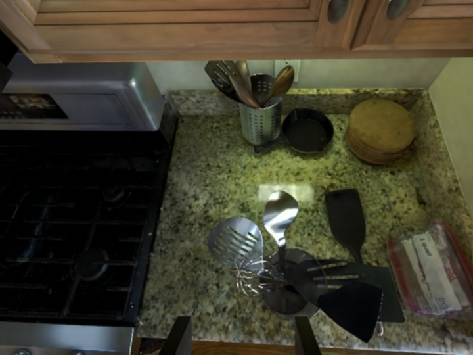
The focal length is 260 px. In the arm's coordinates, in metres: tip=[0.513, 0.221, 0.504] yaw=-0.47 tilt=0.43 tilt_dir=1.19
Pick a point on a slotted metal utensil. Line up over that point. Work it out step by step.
Slotted metal utensil: pixel (236, 225)
Spot straight below the gripper: (260, 305)
Gap right in the picture ~ -0.037 m
Gap up in the picture ~ 0.129 m
Picture right, in the arm's axes = (cos(yaw), sin(yaw)) = (cos(-0.47), sin(-0.47)) = (0.892, -0.453)
Picture up, in the arm's axes = (-sin(yaw), cos(yaw)) = (0.453, 0.892)
Move = gap right * picture right + gap up * picture up = -0.037 * (0.892, -0.453) + 0.129 * (0.453, 0.892) = (0.025, 0.132) m
Goal = tip + move = (0.513, 0.221) + (0.025, 0.132) = (0.538, 0.353) m
Distance to move = sqrt(0.025**2 + 0.132**2) = 0.134 m
Lined up already (within 0.02 m)? 0.134 >= 0.02, so no
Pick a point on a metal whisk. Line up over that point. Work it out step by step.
Metal whisk: pixel (240, 269)
Spot straight below the gripper: (260, 305)
Gap right in the picture ~ -0.027 m
Gap up in the picture ~ 0.056 m
Picture right, in the arm's axes = (cos(yaw), sin(yaw)) = (cos(-0.47), sin(-0.47)) = (0.892, -0.453)
Picture up, in the arm's axes = (-sin(yaw), cos(yaw)) = (0.453, 0.892)
Move = gap right * picture right + gap up * picture up = -0.027 * (0.892, -0.453) + 0.056 * (0.453, 0.892) = (0.001, 0.062) m
Goal = tip + move = (0.513, 0.221) + (0.001, 0.062) = (0.514, 0.283) m
Distance to move = sqrt(0.001**2 + 0.062**2) = 0.062 m
Lined up already (within 0.02 m)? 0.062 >= 0.02, so no
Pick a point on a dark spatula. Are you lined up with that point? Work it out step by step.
Dark spatula: pixel (357, 309)
Spot straight below the gripper: (260, 305)
Gap right in the picture ~ 0.153 m
Gap up in the picture ~ 0.000 m
Picture right, in the arm's axes = (cos(yaw), sin(yaw)) = (cos(-0.47), sin(-0.47)) = (0.892, -0.453)
Picture up, in the arm's axes = (-sin(yaw), cos(yaw)) = (0.453, 0.892)
Move = gap right * picture right + gap up * picture up = 0.153 * (0.892, -0.453) + 0.000 * (0.453, 0.892) = (0.136, -0.069) m
Goal = tip + move = (0.513, 0.221) + (0.136, -0.069) = (0.649, 0.152) m
Distance to move = sqrt(0.136**2 + (-0.069)**2) = 0.153 m
Lined up (within 0.02 m)? 0.153 >= 0.02, so no
